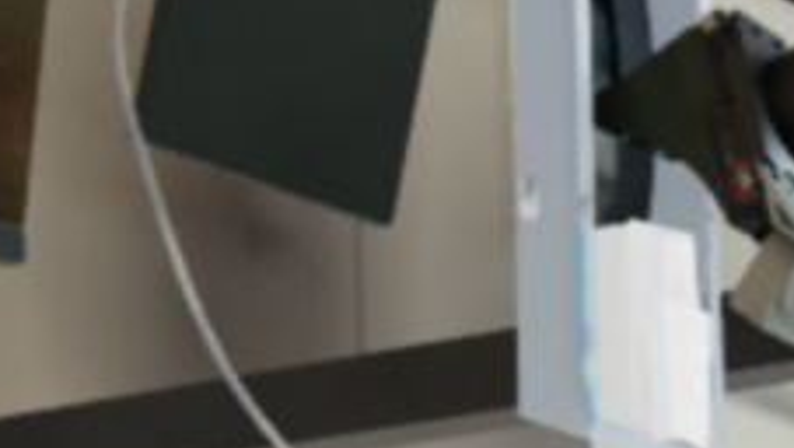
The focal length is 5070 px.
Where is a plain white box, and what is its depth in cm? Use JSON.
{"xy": [673, 390], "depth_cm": 237.8}
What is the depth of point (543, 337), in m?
2.35
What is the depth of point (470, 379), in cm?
263.8
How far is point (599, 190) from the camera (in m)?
2.41
